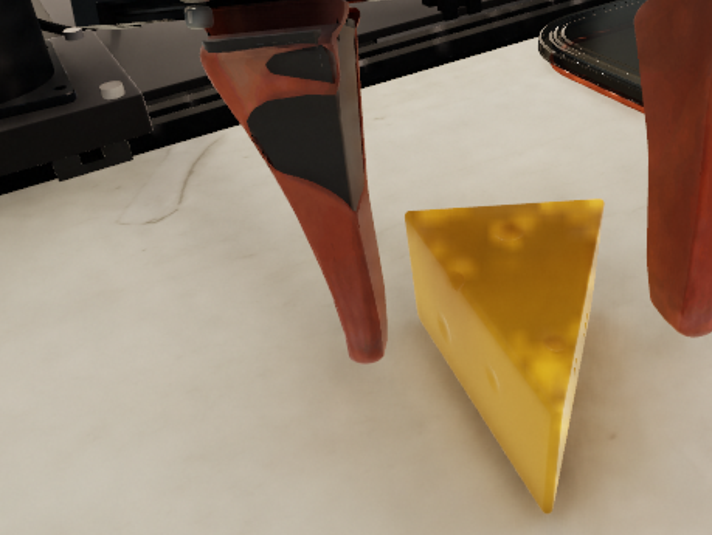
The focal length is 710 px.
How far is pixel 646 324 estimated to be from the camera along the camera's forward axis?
0.184m

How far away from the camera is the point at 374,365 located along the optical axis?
7.29 inches

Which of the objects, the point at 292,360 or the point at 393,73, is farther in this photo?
the point at 393,73

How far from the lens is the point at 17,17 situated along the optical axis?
0.916ft

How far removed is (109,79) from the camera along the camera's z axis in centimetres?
30.4

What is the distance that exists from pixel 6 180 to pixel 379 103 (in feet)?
0.621

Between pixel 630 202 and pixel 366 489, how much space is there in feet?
0.448

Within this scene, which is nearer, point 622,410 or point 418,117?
point 622,410

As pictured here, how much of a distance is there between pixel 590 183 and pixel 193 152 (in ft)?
0.529

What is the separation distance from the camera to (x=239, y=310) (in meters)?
0.210

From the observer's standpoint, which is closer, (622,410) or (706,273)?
(706,273)

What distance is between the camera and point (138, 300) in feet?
0.723

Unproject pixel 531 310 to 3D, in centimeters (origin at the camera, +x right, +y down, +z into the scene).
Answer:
(3.6, 0.9, 14.3)

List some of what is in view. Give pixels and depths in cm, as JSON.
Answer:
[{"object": "yellow cheese", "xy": [490, 332], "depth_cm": 14.1}]

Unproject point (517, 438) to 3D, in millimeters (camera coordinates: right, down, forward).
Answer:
(33, 35, 145)

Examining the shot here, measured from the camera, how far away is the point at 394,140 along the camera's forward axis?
288mm

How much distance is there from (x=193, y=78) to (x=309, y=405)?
28.8 centimetres

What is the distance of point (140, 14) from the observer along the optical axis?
0.139 meters
